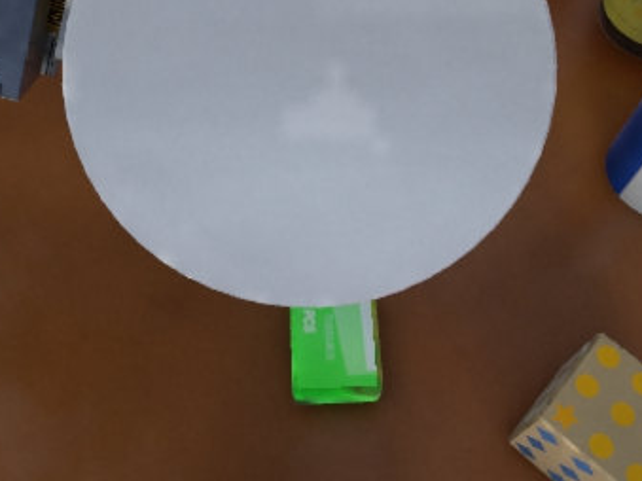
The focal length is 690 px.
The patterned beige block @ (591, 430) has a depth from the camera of 31.1 cm.
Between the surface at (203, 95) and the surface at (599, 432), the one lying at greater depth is the surface at (599, 432).
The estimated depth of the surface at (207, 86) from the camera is 9.4 cm.
